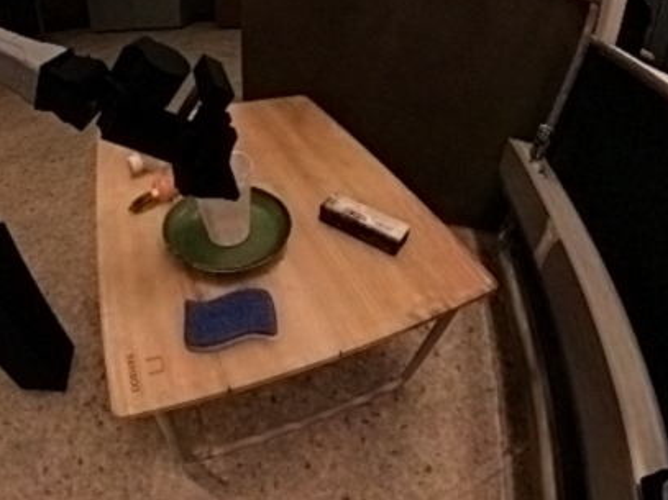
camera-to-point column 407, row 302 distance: 56.4 centimetres
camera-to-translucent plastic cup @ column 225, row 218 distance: 54.4 centimetres
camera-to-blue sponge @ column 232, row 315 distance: 48.6 centimetres
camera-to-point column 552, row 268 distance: 76.2 centimetres
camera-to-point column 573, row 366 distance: 61.8 centimetres
